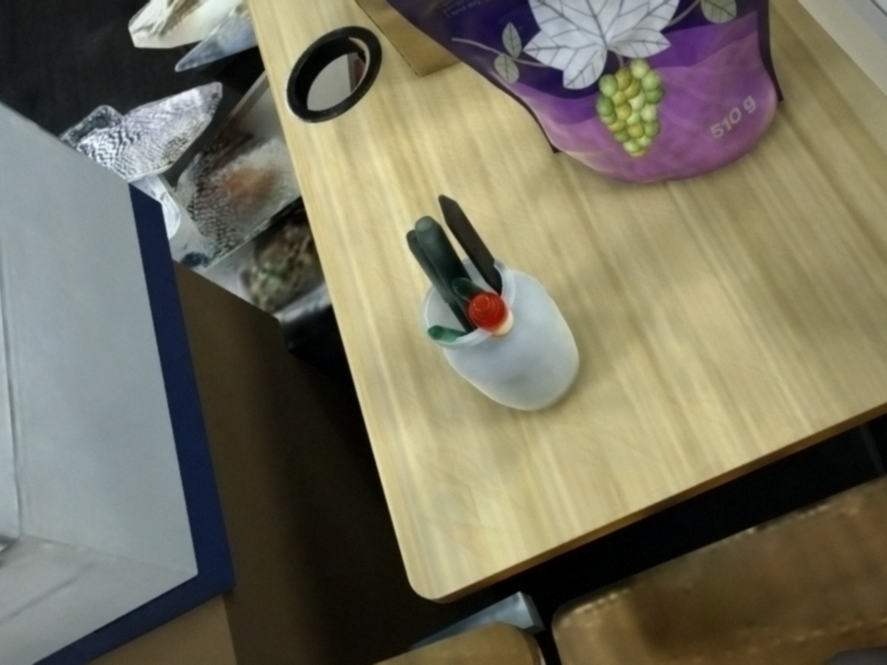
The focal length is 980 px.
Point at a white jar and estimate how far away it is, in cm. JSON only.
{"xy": [540, 343], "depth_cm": 55.5}
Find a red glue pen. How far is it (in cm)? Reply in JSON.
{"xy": [495, 321], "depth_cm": 52.0}
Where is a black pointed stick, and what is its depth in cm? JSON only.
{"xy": [479, 259], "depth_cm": 53.0}
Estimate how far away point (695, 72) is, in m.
0.553
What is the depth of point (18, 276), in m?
0.867
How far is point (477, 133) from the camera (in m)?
0.723
